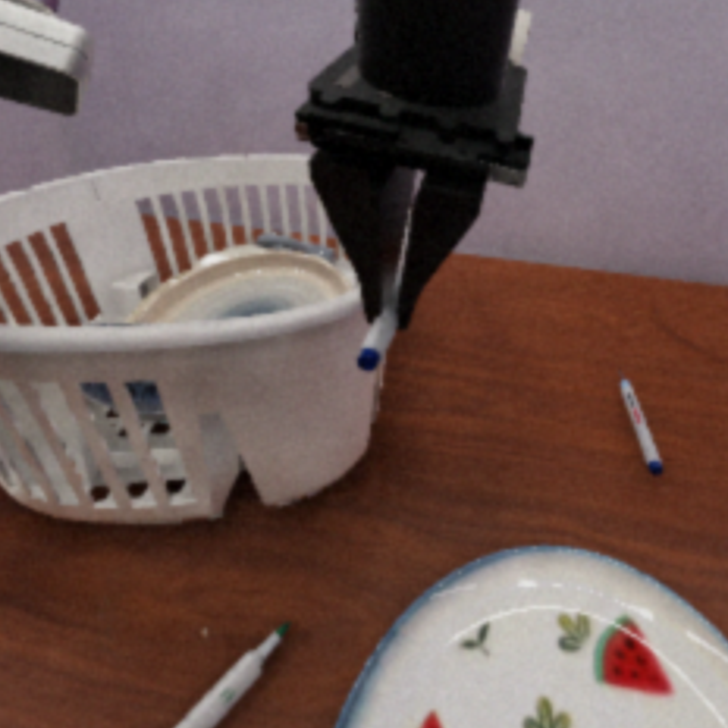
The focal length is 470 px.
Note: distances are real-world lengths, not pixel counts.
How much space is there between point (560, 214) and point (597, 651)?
1.712 ft

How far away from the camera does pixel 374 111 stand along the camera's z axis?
0.491ft

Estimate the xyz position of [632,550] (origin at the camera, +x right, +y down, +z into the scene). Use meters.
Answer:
(0.185, 0.117, 0.309)

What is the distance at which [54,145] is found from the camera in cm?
90.7

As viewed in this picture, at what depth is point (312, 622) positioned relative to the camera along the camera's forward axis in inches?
12.81

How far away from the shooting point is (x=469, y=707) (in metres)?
0.270

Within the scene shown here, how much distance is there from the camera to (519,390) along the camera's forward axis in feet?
1.456

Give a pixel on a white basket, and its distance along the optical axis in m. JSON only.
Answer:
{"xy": [20, 403], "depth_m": 0.400}

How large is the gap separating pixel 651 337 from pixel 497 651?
367mm

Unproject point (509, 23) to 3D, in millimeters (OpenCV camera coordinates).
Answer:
(50, -117, 129)

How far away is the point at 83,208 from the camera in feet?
1.741

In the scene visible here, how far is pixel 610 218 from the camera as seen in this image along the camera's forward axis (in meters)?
0.571

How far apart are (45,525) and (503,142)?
1.278 feet

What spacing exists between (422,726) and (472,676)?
0.029 m

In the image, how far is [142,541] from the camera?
1.281 ft
